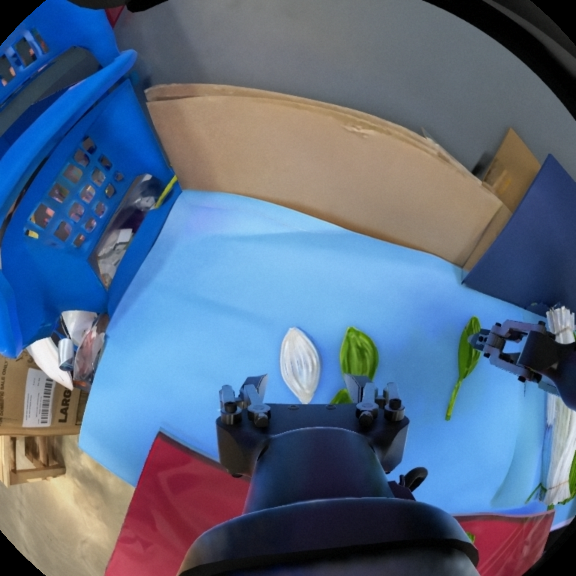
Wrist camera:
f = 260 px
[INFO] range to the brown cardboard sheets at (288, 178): 288 millimetres
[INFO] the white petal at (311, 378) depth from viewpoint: 252 millimetres
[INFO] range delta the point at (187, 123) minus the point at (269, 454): 161 millimetres
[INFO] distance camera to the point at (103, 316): 370 millimetres
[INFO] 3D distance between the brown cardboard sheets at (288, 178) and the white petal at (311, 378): 224 millimetres
